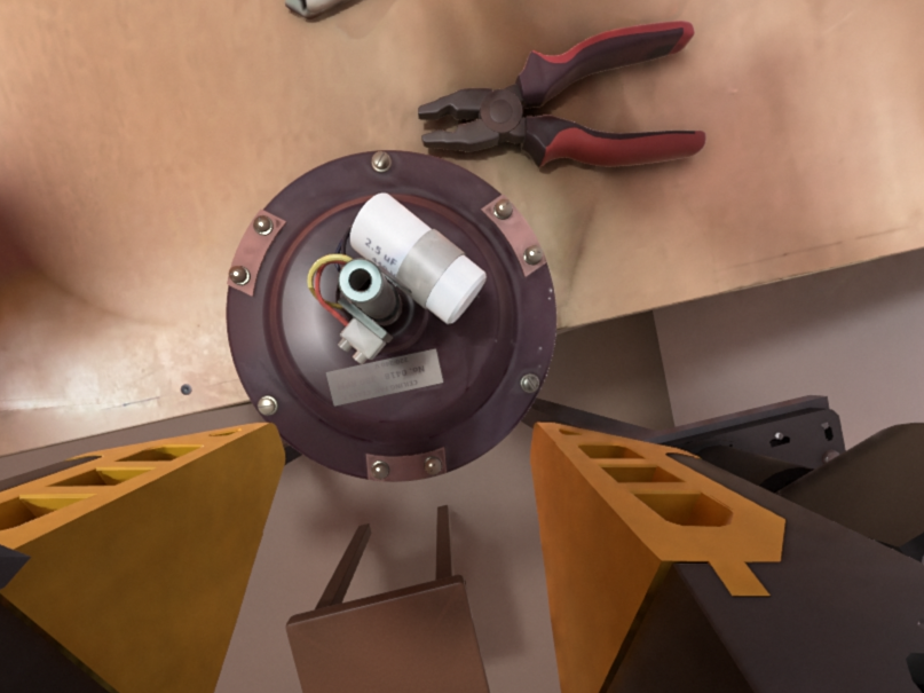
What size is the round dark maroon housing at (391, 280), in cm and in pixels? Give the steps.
Physical size ≈ 18.2 cm
Opposite edges: (391, 150), (391, 481)
Size in pixels = 481 - 150 = 331 px
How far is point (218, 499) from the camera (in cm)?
7.1
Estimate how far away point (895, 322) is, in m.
0.513
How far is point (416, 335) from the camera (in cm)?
15.8
